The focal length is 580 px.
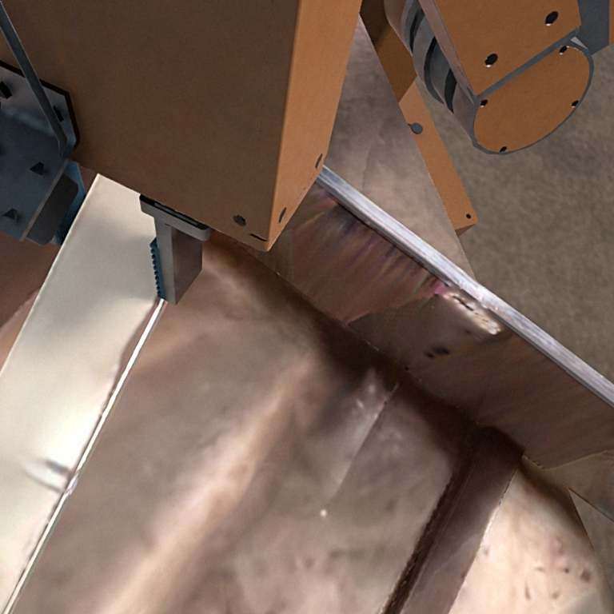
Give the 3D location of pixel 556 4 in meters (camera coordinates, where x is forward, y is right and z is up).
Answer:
(0.220, 0.094, 0.114)

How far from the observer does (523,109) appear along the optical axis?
0.28 meters

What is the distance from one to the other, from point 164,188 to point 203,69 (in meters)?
0.05

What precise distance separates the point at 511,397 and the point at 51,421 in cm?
38.1

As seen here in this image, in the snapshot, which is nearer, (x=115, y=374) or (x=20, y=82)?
(x=20, y=82)

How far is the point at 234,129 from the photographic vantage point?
14.6 cm

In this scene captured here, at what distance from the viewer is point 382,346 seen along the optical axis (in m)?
0.57

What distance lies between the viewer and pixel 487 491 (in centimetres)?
54.5

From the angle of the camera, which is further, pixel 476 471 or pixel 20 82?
pixel 476 471

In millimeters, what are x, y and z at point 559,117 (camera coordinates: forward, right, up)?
(292, 126, 95)

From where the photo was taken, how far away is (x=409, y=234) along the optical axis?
1.369ft

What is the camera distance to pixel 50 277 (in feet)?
0.87

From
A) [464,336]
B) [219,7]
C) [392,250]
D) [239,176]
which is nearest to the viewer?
[219,7]

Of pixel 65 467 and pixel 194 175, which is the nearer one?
pixel 194 175

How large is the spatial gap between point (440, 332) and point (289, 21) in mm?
395

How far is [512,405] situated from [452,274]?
0.17m

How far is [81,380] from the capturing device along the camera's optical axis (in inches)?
10.40

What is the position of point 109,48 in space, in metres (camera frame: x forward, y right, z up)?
(0.143, -0.048, 0.064)

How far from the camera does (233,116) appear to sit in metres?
0.14

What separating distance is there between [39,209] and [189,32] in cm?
7.8

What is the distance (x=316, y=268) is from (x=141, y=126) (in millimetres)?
362

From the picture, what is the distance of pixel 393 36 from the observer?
2.832 feet

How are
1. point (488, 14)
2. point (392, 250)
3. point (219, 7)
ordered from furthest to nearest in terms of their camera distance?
point (392, 250), point (488, 14), point (219, 7)
